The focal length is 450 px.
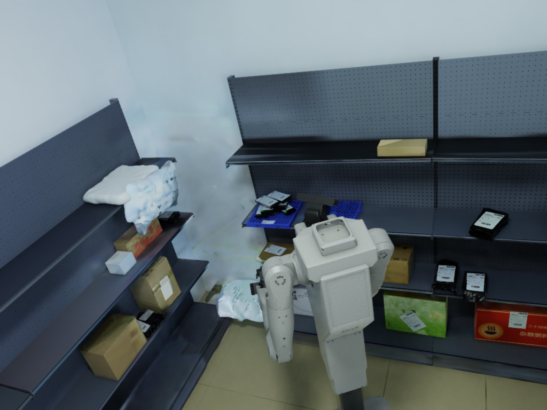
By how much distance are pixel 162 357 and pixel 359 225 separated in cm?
228.2

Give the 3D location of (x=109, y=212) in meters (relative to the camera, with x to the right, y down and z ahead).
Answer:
(-0.907, 0.040, 2.484)

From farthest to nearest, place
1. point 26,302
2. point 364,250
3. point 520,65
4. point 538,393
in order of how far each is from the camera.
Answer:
1. point 538,393
2. point 26,302
3. point 520,65
4. point 364,250

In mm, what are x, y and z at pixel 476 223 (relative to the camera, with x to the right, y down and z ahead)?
(1100, 100, 2433)

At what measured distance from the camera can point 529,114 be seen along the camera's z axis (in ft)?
7.470

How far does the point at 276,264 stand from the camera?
1.793 metres

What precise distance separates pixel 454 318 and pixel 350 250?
1951 mm

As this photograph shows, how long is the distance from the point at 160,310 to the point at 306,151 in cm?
143.6

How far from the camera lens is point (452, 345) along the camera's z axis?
295.0cm

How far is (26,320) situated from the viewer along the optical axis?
235.0 centimetres

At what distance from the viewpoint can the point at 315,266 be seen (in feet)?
5.115

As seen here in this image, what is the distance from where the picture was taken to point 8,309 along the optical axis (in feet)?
7.397

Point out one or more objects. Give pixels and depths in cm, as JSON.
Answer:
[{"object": "white sack", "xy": [127, 188], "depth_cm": 251.9}, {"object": "carton", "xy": [121, 337], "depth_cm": 262.4}, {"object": "tan box", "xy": [415, 149], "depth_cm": 231.5}]

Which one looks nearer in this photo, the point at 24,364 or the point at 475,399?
the point at 24,364

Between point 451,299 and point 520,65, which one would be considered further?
point 451,299

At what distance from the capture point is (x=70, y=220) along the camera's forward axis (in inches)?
98.40

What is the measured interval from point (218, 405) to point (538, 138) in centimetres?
256.6

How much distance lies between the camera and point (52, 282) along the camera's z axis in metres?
2.485
